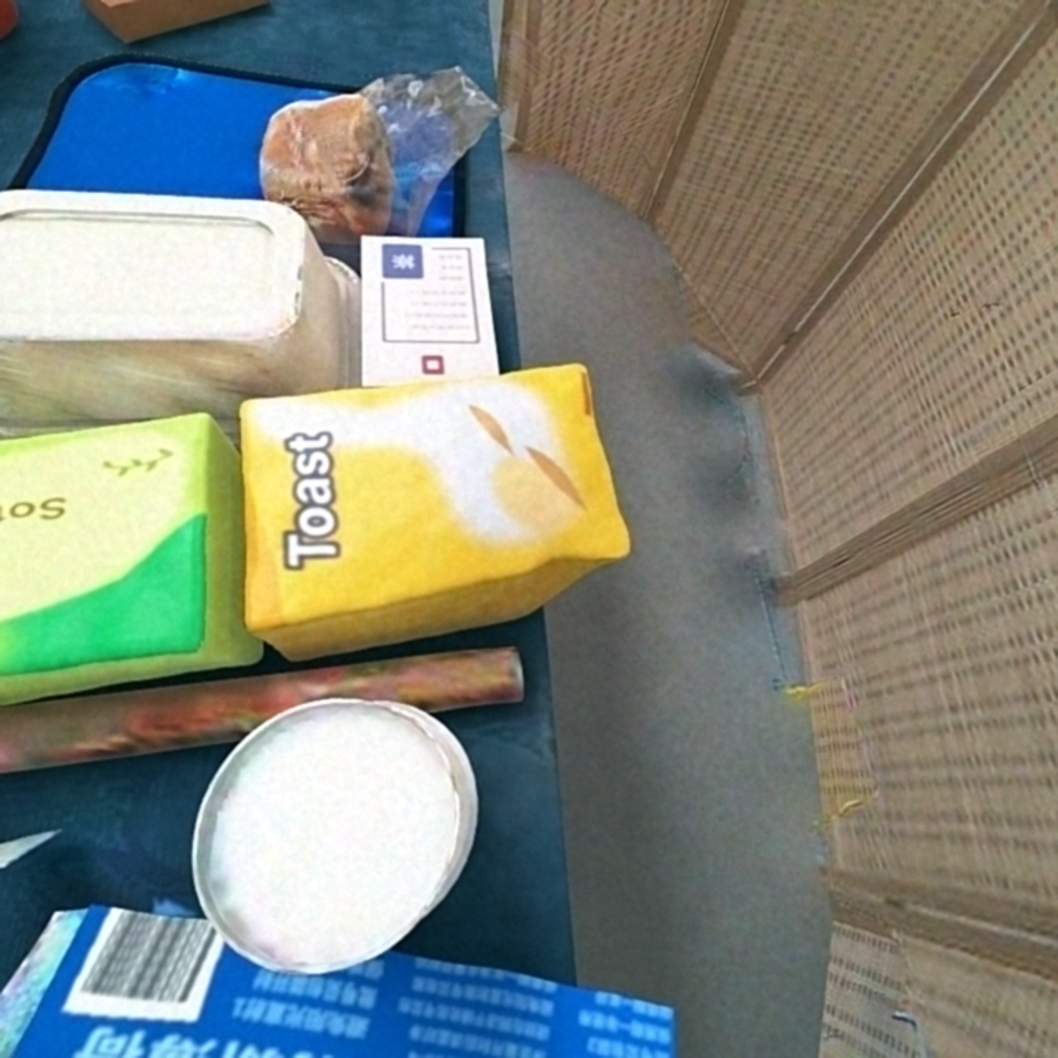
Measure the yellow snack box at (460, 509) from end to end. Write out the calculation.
Actual span ~ 14.7 cm
Edges: (245, 533), (614, 492)
Apparent span = sqrt((614 - 245)**2 + (533 - 492)**2) = 371 px
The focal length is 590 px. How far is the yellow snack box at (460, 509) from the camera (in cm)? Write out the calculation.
Depth = focal length * actual span / apparent span = 590 * 14.7 / 371 = 23.4 cm
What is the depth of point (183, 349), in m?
0.246
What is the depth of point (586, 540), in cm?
23.6
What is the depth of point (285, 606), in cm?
21.5
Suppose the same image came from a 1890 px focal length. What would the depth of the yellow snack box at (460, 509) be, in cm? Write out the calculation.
Depth = focal length * actual span / apparent span = 1890 * 14.7 / 371 = 74.9 cm
